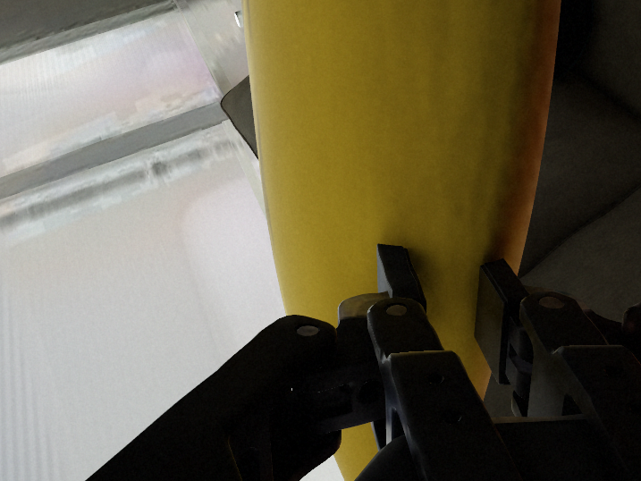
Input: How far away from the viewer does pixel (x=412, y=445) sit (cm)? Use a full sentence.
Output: The z-distance from the camera to pixel (x=412, y=445) is 8.7 cm.
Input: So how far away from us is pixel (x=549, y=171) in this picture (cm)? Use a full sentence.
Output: Pixel (x=549, y=171) sits 74.6 cm from the camera.
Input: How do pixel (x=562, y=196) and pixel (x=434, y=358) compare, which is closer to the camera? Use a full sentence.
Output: In this photo, of pixel (x=562, y=196) and pixel (x=434, y=358), the one closer to the camera is pixel (x=434, y=358).
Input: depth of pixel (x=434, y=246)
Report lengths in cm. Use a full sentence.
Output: The distance between the lens and pixel (x=434, y=246) is 15.5 cm.
